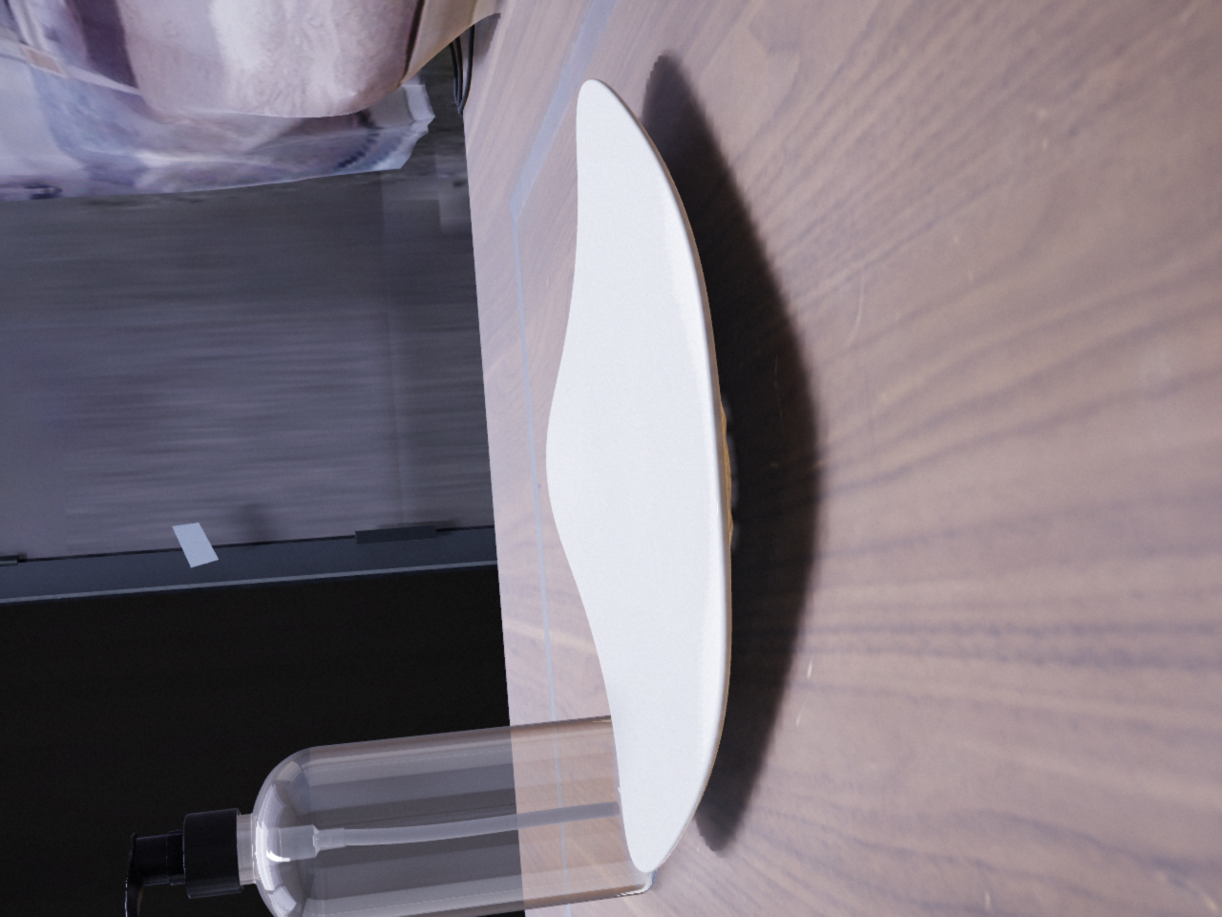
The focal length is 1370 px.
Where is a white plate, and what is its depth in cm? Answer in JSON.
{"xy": [643, 597], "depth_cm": 48.6}
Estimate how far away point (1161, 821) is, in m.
0.195
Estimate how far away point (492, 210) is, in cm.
88.0
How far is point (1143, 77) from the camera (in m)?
0.187
